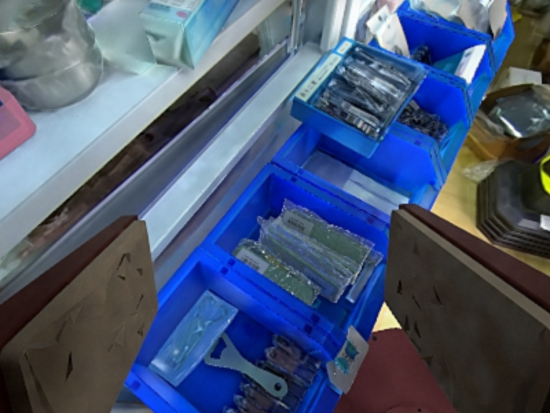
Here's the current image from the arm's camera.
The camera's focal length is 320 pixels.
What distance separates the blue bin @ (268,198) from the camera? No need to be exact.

0.39 meters.

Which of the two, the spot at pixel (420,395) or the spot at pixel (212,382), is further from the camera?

The spot at pixel (420,395).

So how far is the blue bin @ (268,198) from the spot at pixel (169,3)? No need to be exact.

0.22 meters.

